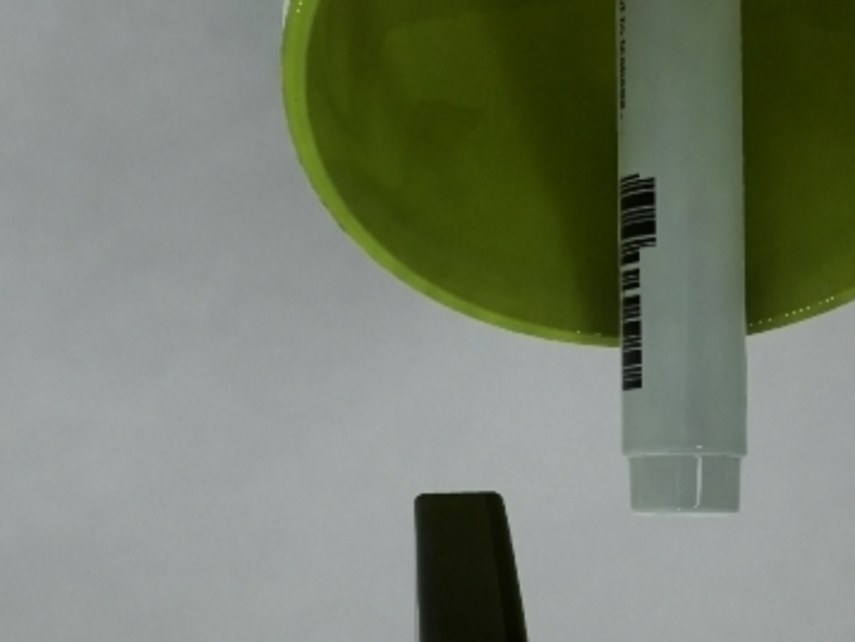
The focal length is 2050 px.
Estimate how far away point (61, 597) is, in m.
0.45
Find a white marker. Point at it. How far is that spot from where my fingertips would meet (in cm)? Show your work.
Where the fingertips would meet: at (744, 599), depth ~ 17.1 cm
White marker: at (666, 238), depth ~ 23.5 cm
Forward = object depth - fingertip depth = 23.5 - 17.1 = 6.4 cm
Right of the fingertips ~ 0.2 cm
Down from the fingertips ~ -3.1 cm
Total distance = sqrt(forward**2 + right**2 + down**2) = sqrt(6.4**2 + 0.2**2 + (-3.1)**2) = 7.1 cm
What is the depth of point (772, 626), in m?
0.46
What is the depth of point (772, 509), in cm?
42.7
